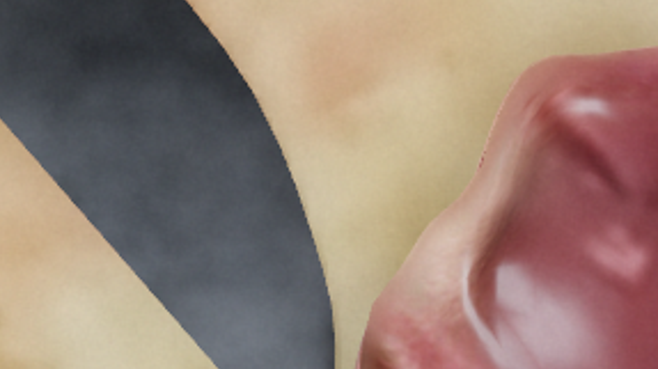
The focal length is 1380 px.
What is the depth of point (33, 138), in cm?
18.3
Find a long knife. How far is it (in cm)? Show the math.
Location: (214, 214)
Edge pixels: (50, 176), (212, 35)
Apparent size = sqrt((212 - 50)^2 + (176 - 35)^2) = 215 px
Actual size: about 2.9 cm
Depth = focal length * actual size / apparent size = 1380 * 2.9 / 215 = 18.6 cm
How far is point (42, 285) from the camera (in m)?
0.194
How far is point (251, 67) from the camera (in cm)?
18.3
